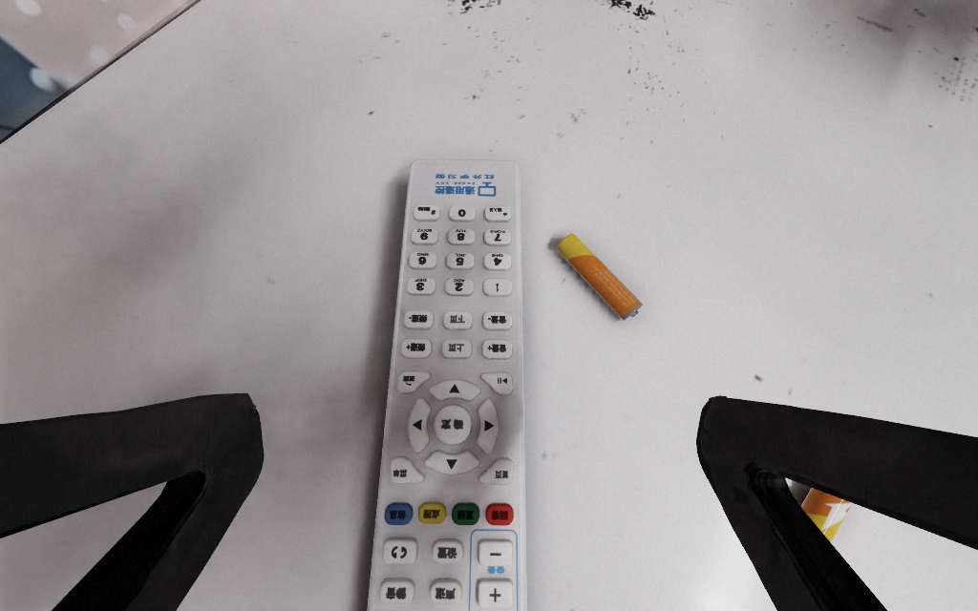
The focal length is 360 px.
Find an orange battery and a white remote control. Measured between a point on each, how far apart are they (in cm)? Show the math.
Orange battery: at (627, 305), depth: about 14.5 cm
White remote control: at (475, 515), depth: about 11.1 cm
Offset across the image: about 8.9 cm
Depth offset = 14.5 - 11.1 = 3.4 cm
Distance = sqrt(offset across the image^2 + depth offset^2) = sqrt(8.9^2 + 3.4^2) = 9.5 cm
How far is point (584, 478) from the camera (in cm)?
13.2
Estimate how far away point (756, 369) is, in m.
0.147
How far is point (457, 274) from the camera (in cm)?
13.8
